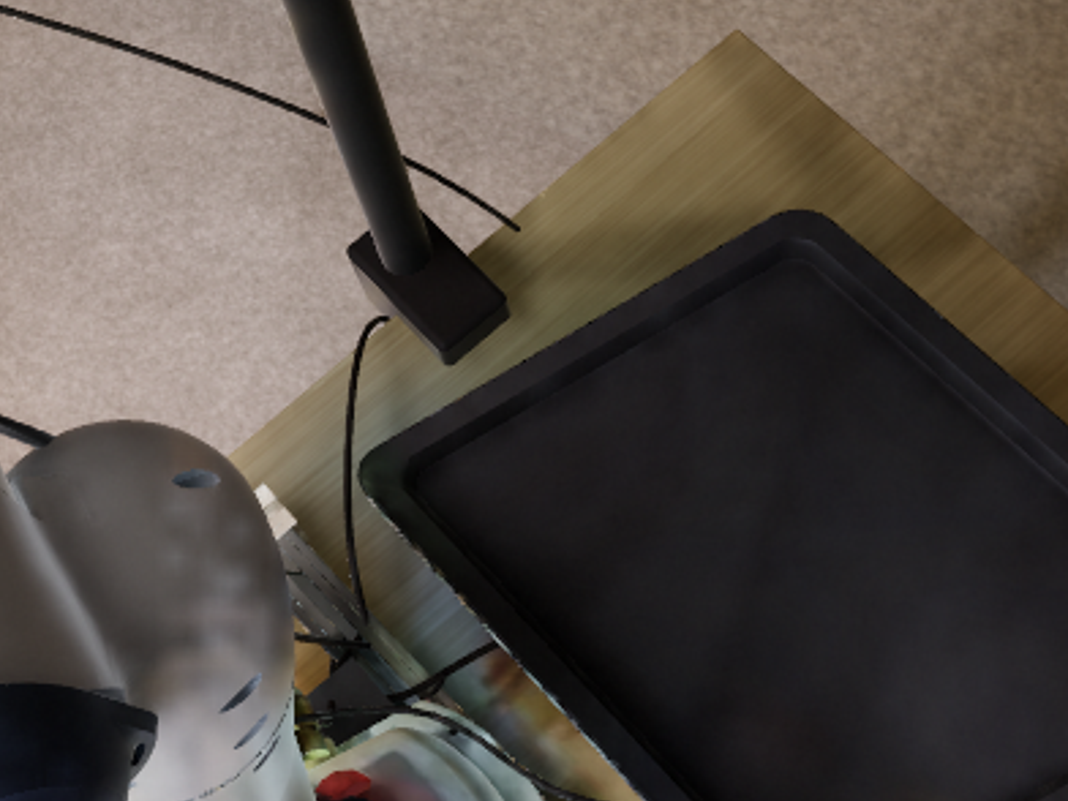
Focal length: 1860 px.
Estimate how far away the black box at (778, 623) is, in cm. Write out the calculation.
True size ≈ 29.6 cm
Edge pixels: (615, 773), (1032, 393)
Size in the image = √((1032 - 615)² + (773 - 393)²) = 564 px
Distance from the camera = focal length · true size / size in the image = 1860 · 29.6 / 564 = 97.6 cm
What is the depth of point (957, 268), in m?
1.235
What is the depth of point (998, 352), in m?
1.210
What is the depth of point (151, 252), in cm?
217.0
